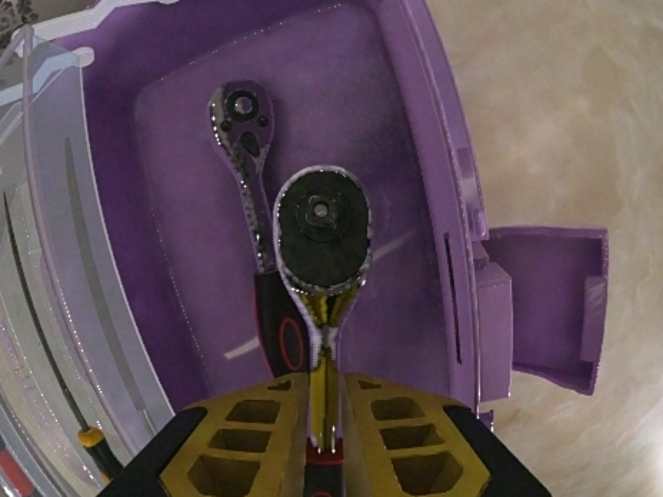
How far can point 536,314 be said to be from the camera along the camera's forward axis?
8.0 cm

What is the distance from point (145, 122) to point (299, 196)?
0.129 m

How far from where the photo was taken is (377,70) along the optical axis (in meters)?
0.123

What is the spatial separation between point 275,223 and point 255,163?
54mm

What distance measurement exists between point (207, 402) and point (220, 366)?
0.120 metres

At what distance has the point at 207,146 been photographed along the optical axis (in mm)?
146

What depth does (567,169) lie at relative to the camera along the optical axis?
0.115m

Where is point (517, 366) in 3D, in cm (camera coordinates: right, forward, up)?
(5.9, 8.5, -3.6)

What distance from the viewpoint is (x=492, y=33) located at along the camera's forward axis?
4.31 inches

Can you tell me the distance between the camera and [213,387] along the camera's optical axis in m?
0.179

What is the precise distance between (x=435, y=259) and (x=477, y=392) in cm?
7.4

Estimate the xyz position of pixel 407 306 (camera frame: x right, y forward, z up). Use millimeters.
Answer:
(35, 143, -26)

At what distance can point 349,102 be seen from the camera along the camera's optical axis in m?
0.129

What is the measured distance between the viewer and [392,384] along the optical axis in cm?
7.7

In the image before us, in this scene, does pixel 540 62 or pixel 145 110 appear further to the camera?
pixel 145 110

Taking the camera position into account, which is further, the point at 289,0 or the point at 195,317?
the point at 195,317

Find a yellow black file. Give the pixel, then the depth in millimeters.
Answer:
(86,436), 98 millimeters
